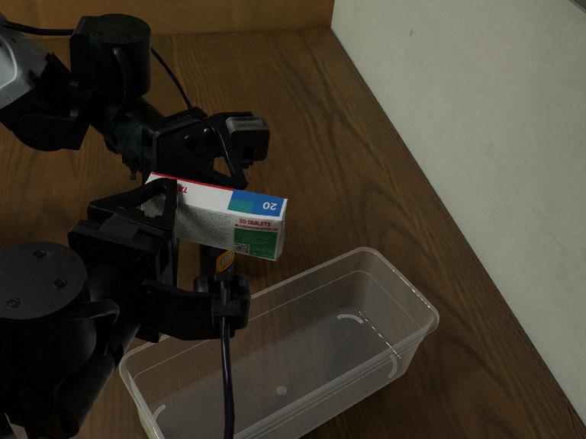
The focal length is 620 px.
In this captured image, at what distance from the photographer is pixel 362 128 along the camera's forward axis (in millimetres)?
1077

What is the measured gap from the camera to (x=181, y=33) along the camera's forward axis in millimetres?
1260

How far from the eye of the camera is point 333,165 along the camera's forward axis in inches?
39.16

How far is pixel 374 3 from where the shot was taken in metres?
1.11

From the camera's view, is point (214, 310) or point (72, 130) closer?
point (214, 310)

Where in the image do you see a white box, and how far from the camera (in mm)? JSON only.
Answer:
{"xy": [241, 229], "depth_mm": 505}

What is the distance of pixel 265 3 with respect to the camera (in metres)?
1.26

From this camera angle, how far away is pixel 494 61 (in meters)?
0.78

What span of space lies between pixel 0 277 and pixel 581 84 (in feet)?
1.90

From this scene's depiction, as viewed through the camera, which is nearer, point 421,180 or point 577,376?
point 577,376

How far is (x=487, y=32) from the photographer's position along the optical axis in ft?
2.59

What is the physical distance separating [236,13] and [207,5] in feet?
0.20

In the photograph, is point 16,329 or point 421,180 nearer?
point 16,329

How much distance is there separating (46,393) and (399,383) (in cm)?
45.5

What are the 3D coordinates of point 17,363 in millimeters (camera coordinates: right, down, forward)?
(-150, 78, 335)

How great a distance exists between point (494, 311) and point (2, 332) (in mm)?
641

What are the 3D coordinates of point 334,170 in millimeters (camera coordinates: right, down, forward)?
(66, -79, 985)

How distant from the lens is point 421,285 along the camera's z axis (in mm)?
825
